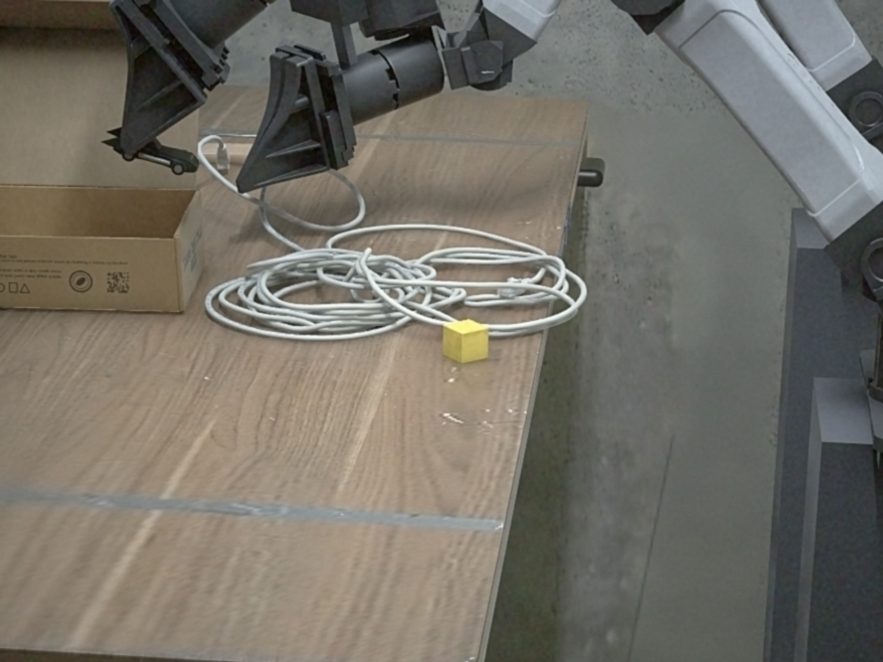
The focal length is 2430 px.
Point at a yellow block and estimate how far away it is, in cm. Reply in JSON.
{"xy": [467, 342], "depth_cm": 180.8}
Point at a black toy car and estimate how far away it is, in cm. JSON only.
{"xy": [153, 149], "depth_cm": 186.8}
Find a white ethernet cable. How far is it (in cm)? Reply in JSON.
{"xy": [313, 265], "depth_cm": 197.9}
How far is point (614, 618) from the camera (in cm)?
291.1
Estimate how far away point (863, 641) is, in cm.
172.4
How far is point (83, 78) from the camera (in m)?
2.040
